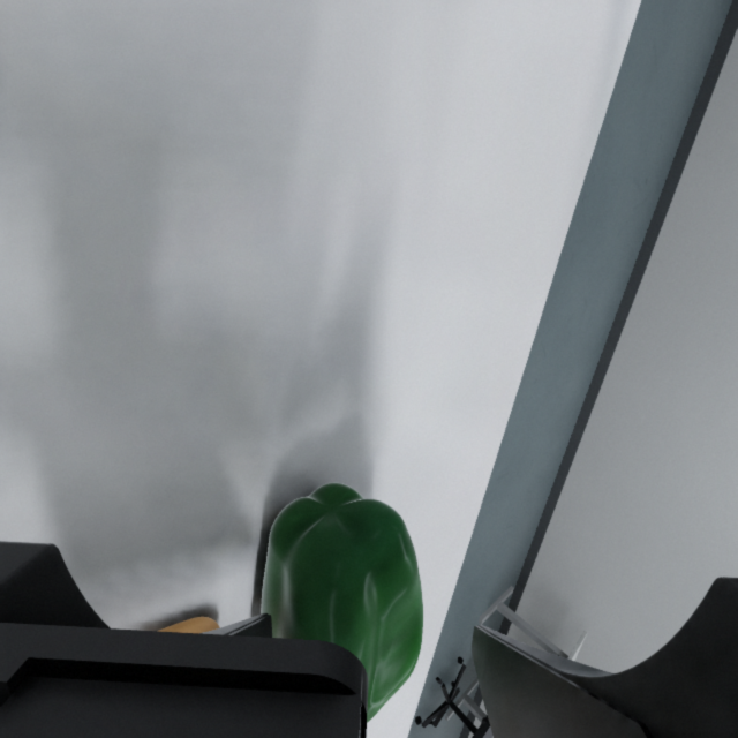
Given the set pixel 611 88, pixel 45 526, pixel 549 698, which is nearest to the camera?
pixel 549 698

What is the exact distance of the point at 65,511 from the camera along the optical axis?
110 mm

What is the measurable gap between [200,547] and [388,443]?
10.2 cm

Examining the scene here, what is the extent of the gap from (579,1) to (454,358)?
0.636ft

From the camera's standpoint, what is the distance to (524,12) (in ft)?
0.56

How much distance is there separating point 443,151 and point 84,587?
0.687 feet

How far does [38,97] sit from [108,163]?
0.01m

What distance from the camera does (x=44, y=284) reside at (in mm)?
90

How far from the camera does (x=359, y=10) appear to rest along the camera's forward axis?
12.0 cm

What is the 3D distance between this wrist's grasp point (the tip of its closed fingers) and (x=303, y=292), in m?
0.13

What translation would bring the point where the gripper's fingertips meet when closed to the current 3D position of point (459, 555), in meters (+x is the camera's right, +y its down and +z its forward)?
(0.080, 0.073, 0.204)

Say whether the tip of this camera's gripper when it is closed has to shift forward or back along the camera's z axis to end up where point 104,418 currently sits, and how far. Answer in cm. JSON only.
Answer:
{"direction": "back", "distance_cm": 2.9}

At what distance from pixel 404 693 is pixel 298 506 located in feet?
1.11

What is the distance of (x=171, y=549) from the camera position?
13.8 cm

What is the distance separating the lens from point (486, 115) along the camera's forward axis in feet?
0.58

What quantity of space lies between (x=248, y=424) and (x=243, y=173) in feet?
0.28

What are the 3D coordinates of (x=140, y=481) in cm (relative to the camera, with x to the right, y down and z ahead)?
(-7.3, 3.6, 12.2)

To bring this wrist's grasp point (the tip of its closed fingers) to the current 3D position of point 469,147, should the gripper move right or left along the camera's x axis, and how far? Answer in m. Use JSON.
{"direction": "right", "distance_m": 0.046}

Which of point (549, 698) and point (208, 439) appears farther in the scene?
point (208, 439)

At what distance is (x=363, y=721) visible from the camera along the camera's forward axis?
3.4cm

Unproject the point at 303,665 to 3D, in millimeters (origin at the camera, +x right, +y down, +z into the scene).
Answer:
(-6, 26, 33)

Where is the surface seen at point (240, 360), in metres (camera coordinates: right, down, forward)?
(-0.045, -0.003, 0.132)

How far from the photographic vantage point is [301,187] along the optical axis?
126 mm

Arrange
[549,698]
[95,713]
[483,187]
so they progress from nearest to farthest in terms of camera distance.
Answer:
[95,713] < [549,698] < [483,187]

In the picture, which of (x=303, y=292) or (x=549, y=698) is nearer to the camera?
(x=549, y=698)

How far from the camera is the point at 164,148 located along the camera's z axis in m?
0.10

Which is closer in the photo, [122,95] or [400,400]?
[122,95]
